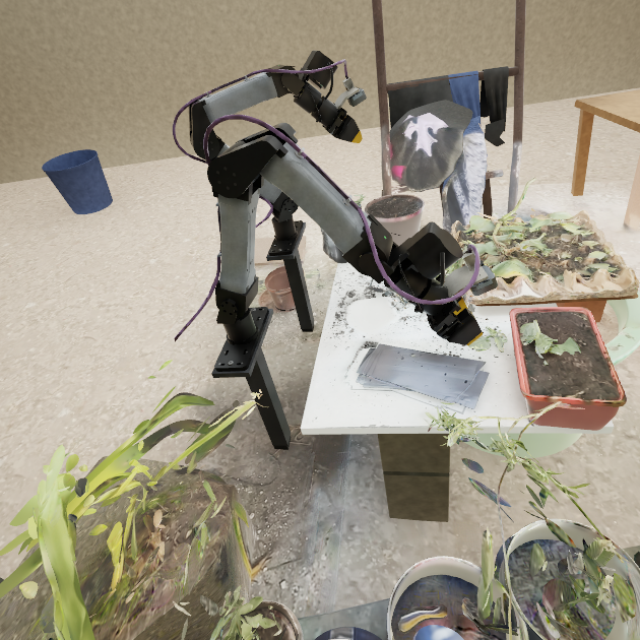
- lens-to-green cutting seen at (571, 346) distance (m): 0.644
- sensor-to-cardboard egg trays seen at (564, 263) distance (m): 0.849
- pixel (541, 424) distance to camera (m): 0.637
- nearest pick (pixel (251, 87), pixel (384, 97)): pixel (251, 87)
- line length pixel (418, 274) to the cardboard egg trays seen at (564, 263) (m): 0.371
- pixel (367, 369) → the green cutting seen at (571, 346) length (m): 0.335
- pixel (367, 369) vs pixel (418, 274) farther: pixel (367, 369)
